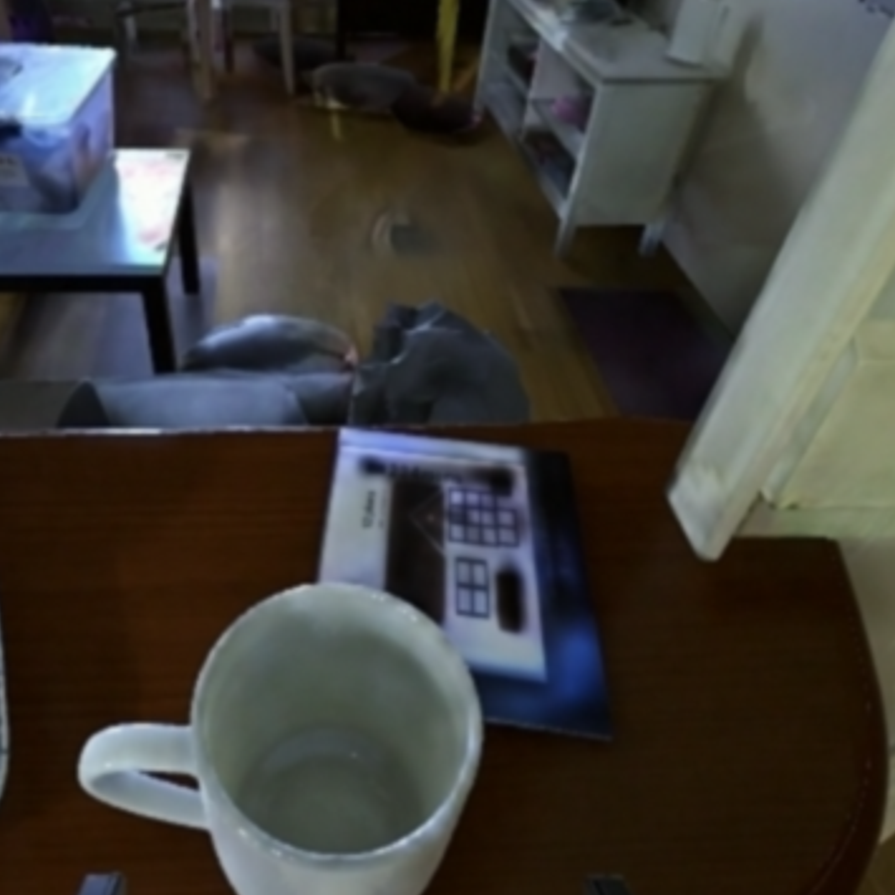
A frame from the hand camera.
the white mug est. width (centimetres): 8.1
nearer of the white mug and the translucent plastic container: white mug
